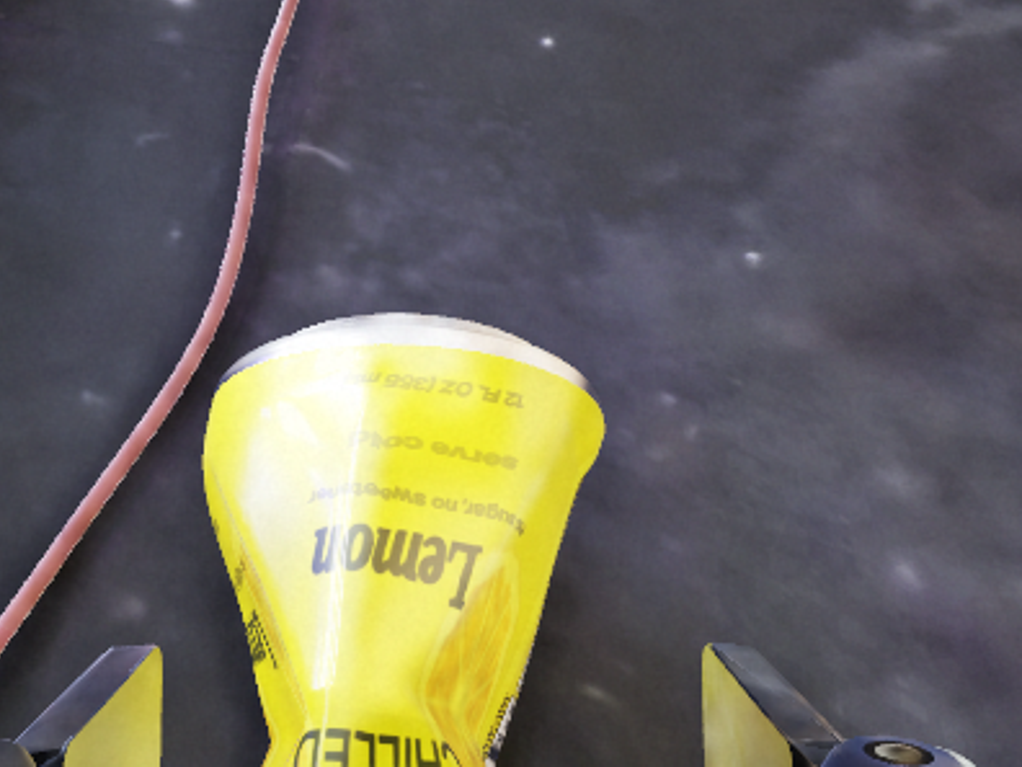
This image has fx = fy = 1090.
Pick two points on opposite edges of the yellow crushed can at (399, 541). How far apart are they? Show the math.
Real size: about 5.5 cm
Opposite edges: (220, 541), (561, 541)
Size in pixels = 561 - 220 = 341 px
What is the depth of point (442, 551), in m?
0.142
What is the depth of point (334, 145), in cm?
26.5
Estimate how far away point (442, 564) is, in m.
0.141
